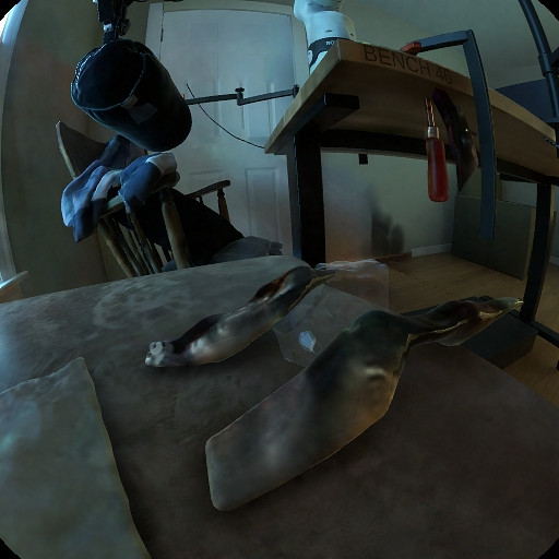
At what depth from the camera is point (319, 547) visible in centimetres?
4.1

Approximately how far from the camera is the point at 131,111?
1.111 ft

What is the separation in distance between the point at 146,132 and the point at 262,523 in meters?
0.64

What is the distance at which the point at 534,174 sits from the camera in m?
0.58

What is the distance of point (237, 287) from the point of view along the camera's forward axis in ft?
0.71

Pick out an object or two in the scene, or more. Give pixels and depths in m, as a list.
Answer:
- shiny plastic packaging (346,319): 0.132 m

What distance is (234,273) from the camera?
0.25 metres

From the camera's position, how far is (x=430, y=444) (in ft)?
0.22

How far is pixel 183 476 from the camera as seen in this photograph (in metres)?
0.06

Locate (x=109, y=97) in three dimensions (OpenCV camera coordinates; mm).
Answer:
(-276, -295, 291)

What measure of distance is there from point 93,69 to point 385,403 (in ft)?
1.77

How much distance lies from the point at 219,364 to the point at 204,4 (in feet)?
7.13

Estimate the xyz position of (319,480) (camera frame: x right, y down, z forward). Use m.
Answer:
(0.012, 0.060, 0.062)

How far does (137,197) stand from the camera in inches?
15.62

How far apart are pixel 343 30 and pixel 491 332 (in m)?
0.94

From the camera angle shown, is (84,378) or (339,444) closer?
(339,444)

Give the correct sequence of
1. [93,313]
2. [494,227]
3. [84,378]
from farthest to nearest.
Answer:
[494,227] → [93,313] → [84,378]

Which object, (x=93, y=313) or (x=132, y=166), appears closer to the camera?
(x=93, y=313)
